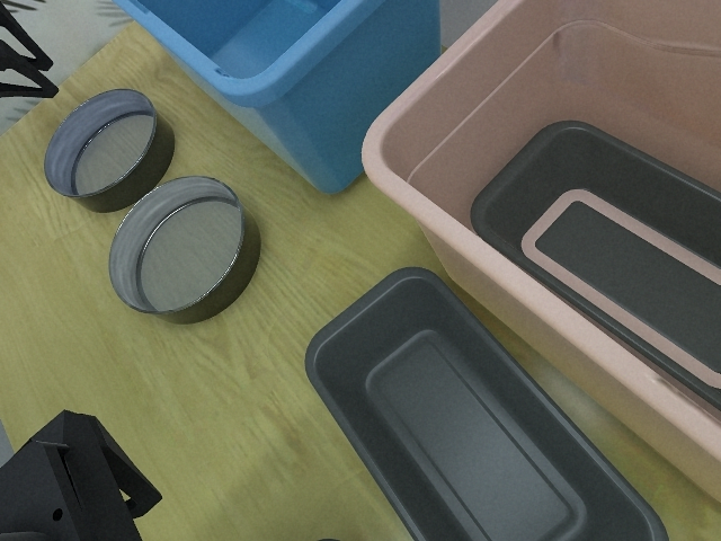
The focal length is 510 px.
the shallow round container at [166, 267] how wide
The true width of the shallow round container at [166, 267] is 15 cm.
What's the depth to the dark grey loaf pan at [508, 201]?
The depth at the dark grey loaf pan at [508, 201] is 41 cm.
